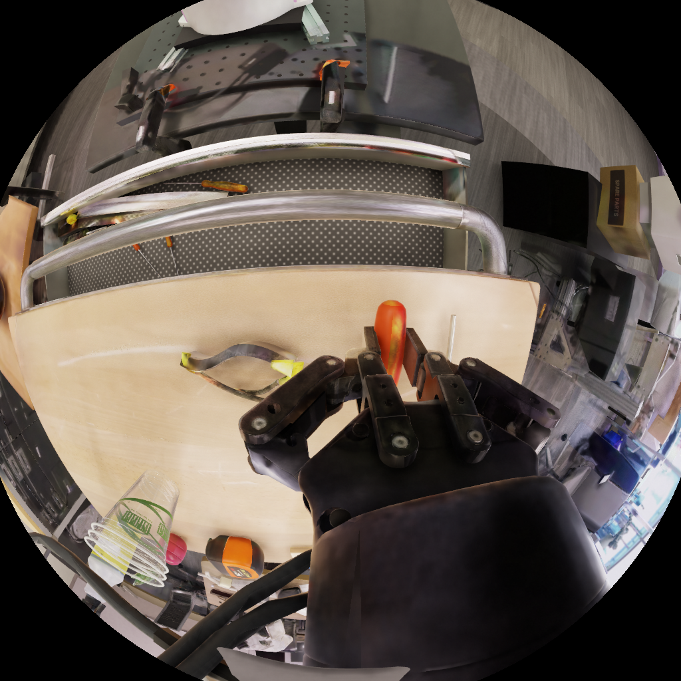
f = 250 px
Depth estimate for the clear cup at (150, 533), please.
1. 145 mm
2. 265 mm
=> 1. 145 mm
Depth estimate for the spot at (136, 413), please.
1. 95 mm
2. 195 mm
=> 2. 195 mm
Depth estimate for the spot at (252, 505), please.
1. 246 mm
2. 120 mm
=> 1. 246 mm
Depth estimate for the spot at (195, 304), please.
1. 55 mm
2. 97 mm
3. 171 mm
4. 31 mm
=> 3. 171 mm
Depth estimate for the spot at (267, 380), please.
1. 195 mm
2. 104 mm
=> 1. 195 mm
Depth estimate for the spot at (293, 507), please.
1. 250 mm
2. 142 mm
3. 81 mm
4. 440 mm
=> 1. 250 mm
